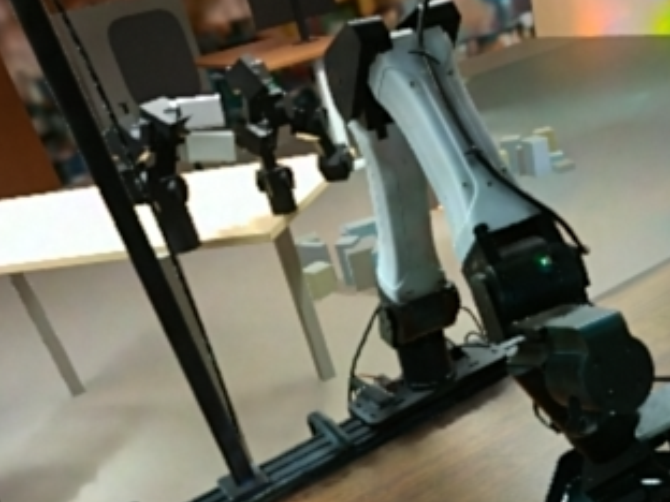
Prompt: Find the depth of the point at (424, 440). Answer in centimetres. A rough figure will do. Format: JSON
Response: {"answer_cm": 86}

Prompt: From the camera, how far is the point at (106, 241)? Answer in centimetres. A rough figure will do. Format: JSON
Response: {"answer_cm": 207}

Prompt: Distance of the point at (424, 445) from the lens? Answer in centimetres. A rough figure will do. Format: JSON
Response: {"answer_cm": 85}

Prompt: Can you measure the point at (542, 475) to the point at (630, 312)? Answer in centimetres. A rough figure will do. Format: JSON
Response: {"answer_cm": 36}

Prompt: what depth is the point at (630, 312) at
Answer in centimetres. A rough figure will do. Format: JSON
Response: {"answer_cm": 101}

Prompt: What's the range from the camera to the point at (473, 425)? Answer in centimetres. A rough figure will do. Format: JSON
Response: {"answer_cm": 86}

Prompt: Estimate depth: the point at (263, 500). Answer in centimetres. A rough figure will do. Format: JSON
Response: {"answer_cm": 82}

